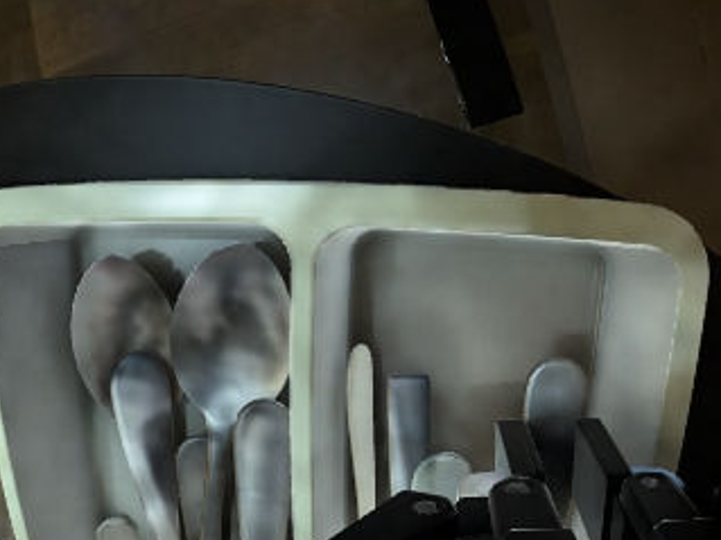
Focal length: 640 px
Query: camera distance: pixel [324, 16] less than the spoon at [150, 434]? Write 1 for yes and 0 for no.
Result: 0
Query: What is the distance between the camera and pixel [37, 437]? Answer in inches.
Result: It's 7.0 in away.
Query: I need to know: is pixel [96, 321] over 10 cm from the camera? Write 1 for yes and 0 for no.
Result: 1
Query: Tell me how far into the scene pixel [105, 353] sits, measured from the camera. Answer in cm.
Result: Close to 19.4 cm.
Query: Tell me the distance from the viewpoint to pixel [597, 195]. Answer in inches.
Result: Looks like 7.2 in.
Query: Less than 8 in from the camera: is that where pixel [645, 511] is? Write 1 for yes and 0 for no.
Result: 1
